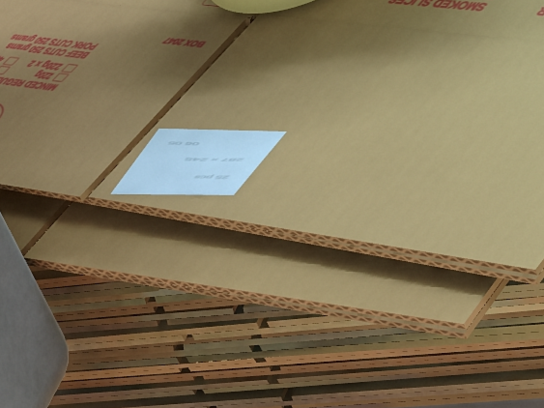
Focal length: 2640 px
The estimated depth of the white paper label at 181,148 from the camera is 1.145 m.
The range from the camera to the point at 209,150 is 1.136 m.
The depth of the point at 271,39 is 1.190 m.
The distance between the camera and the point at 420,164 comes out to 1.067 m.
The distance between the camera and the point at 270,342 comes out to 1.229 m.
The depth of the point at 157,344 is 1.255 m.
